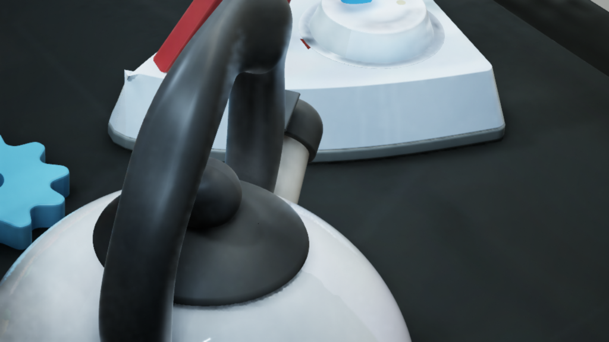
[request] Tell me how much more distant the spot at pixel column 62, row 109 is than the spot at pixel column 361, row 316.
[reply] roughly 17.2 centimeters
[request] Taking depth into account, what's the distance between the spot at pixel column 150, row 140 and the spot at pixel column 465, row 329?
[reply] roughly 16.8 centimeters
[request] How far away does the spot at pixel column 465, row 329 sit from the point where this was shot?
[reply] roughly 61.9 centimeters
